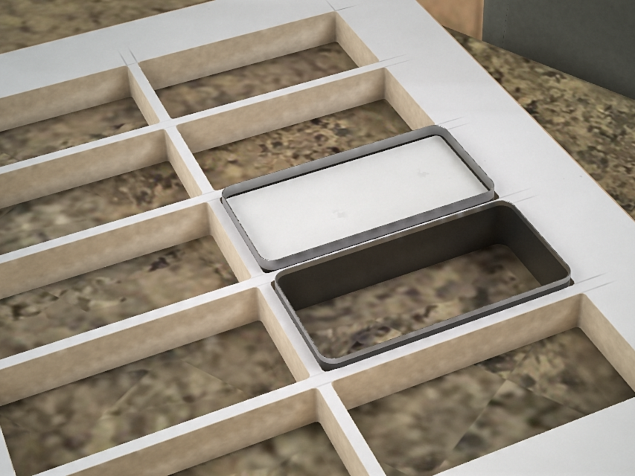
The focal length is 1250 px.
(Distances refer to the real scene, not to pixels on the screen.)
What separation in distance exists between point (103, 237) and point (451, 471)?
18.2 cm

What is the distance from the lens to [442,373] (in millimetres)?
464

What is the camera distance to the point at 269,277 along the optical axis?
0.48 m

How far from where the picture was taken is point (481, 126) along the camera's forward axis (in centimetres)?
55.0

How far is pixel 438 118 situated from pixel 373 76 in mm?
49

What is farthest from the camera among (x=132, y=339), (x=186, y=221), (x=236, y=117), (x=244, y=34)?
(x=244, y=34)

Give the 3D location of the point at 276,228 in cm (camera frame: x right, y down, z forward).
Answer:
(-1.7, -0.4, 50.4)

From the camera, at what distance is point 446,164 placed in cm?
53.1

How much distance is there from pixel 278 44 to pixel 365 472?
11.04 inches

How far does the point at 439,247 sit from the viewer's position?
0.51 meters

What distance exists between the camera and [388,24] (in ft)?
2.03

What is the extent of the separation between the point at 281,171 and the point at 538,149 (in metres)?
0.11

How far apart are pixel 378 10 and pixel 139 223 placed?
19.0cm

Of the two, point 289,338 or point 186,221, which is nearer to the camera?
point 289,338

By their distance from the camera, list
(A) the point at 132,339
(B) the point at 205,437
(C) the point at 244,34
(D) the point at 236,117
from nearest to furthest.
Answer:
(B) the point at 205,437 → (A) the point at 132,339 → (D) the point at 236,117 → (C) the point at 244,34

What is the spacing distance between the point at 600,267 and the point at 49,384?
0.21m

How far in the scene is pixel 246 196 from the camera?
52.1cm

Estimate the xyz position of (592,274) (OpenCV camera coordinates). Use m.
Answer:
(0.105, 0.014, 0.476)

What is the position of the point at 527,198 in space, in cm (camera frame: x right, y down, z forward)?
(8.6, -1.6, 51.2)

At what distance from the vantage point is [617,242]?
1.604ft

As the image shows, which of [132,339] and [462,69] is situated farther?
[462,69]

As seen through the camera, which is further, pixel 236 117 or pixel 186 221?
pixel 236 117

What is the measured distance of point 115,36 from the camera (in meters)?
0.62
